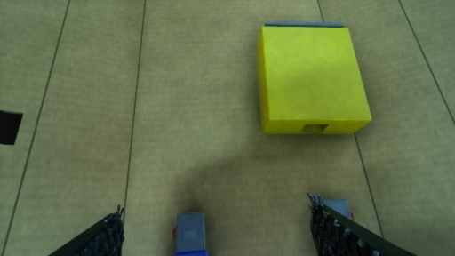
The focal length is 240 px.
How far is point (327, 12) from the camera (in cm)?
20.3
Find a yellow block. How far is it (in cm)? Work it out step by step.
Location: (302, 69)
Endpoints: (258, 81), (360, 75)
Apparent size = √((360 - 258)² + (81 - 75)²) = 102 px
Actual size ≈ 6.4 cm
Depth = focal length × actual size / apparent size = 240 × 6.4 / 102 = 15.1 cm
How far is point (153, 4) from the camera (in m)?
0.203
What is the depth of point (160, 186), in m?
0.146
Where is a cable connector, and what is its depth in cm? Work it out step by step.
Location: (186, 222)
Endpoints: (172, 236), (205, 233)
Apparent size = √((205 - 172)² + (236 - 233)²) = 33 px
Actual size ≈ 1.7 cm
Depth = focal length × actual size / apparent size = 240 × 1.7 / 33 = 12.4 cm
